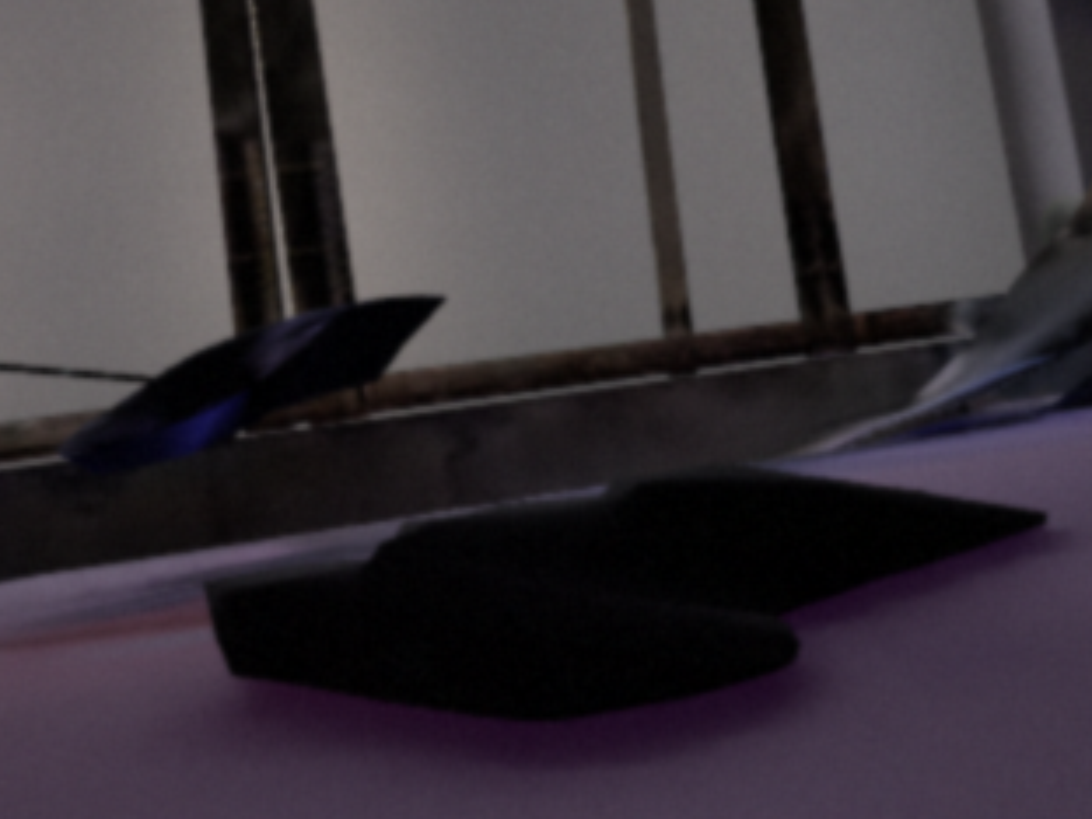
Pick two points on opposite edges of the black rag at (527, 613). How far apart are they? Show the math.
Real span ≈ 16.3 cm
Edges: (236, 675), (1028, 508)
Span in the image = √((1028 - 236)² + (675 - 508)²) = 809 px
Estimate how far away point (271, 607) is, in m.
0.140
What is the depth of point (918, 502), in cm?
18.5
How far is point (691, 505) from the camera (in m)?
0.171
